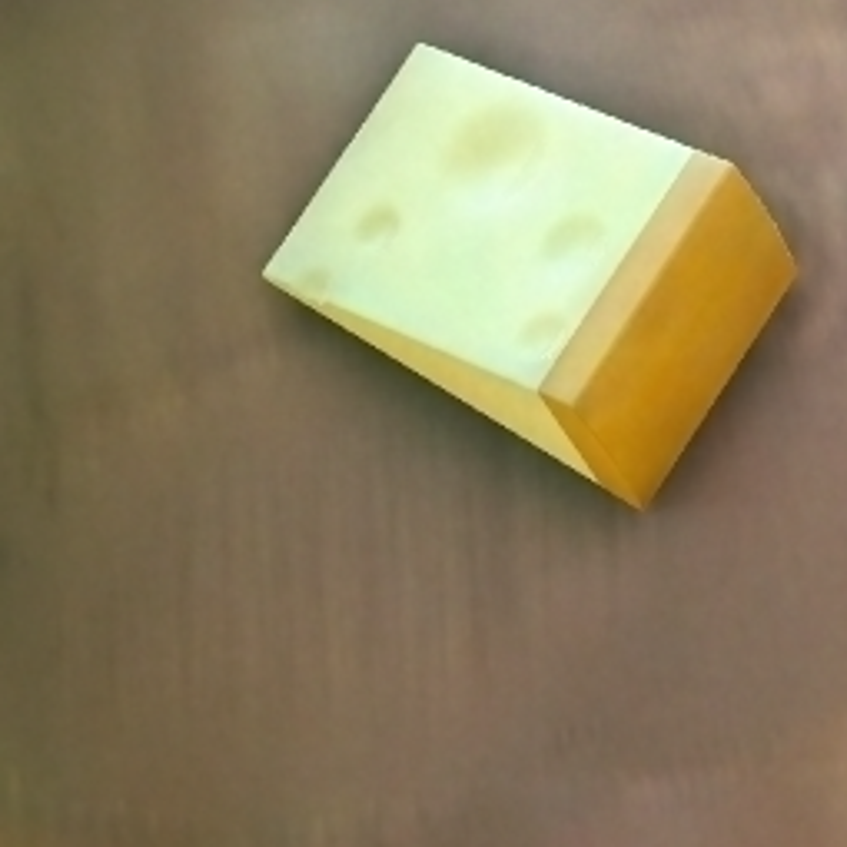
At what distance from the camera does the yellow cheese wedge appear (m)? Digits only. -> 0.860
What is the true length of the yellow cheese wedge, not its size in pixels (m)? Digits only. -> 0.057
In the real world, how wide is the yellow cheese wedge (m)? Digits only. -> 0.040
